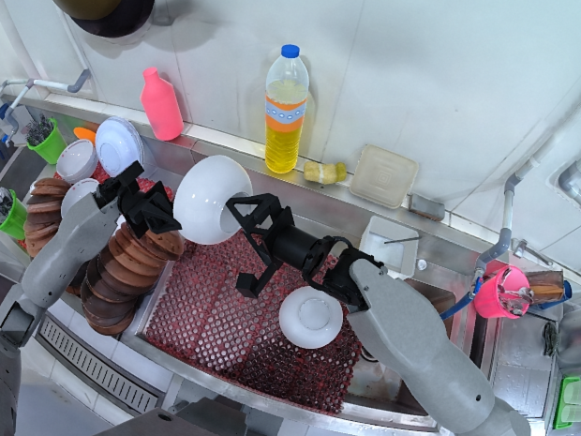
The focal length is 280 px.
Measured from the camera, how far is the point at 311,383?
0.637m

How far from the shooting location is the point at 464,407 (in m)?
0.268

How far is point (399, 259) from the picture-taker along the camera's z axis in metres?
0.721

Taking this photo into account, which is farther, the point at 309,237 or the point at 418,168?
the point at 418,168

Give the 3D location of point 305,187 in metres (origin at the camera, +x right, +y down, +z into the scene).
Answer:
(0.039, -0.079, 0.702)

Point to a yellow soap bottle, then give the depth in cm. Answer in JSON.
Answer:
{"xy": [284, 104], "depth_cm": 49.0}

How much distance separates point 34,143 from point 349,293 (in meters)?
1.254

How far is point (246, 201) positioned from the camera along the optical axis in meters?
0.419

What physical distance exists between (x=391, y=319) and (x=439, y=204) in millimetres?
488

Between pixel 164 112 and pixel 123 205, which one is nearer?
pixel 123 205

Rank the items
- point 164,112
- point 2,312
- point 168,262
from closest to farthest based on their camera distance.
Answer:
1. point 2,312
2. point 164,112
3. point 168,262

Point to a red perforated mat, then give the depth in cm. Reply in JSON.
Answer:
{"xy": [244, 366], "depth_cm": 63.8}

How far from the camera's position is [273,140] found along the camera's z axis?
1.940 ft

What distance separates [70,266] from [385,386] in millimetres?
1053

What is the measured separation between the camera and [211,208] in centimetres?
43.4

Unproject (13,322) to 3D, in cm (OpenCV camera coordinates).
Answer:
(-62.0, 23.4, 36.4)

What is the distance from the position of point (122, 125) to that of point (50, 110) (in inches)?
21.09

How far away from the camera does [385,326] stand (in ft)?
1.020

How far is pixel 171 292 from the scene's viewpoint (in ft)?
2.317
